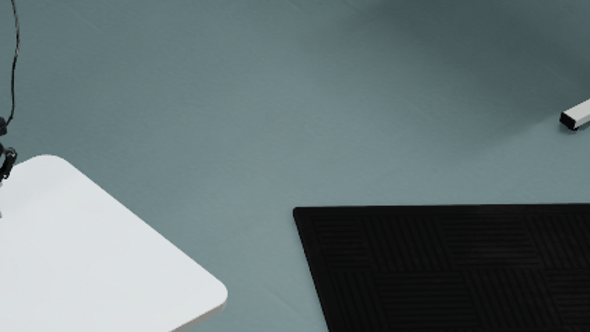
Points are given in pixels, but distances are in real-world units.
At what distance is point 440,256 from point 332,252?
28.9cm

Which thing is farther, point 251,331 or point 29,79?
point 29,79

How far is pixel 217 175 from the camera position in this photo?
19.103 ft

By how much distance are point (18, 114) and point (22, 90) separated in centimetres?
11.3

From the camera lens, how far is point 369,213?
5768 mm

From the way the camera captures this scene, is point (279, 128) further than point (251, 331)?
Yes

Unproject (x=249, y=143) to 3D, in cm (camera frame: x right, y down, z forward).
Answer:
(-12.6, -6.1, 595.8)

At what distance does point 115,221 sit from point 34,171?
0.741ft

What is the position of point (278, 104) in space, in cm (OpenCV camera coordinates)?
(-4.7, -17.3, 612.6)

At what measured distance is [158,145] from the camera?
19.338 ft

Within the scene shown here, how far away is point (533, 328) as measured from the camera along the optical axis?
5.485 metres

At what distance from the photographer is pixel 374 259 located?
5.615 m

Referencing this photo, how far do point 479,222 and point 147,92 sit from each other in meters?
1.018

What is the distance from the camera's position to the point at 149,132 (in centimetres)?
593.3

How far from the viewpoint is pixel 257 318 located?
5381 millimetres

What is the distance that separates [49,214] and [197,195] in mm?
1359

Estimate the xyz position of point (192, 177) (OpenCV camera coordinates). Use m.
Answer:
(-0.276, 0.030, 5.802)

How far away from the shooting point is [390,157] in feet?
19.690

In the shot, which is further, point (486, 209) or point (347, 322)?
point (486, 209)

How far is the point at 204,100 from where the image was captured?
609.1 cm

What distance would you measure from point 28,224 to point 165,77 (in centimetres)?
183.0

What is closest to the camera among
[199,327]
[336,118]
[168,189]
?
[199,327]

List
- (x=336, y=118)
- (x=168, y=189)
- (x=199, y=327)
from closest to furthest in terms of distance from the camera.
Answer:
(x=199, y=327) < (x=168, y=189) < (x=336, y=118)
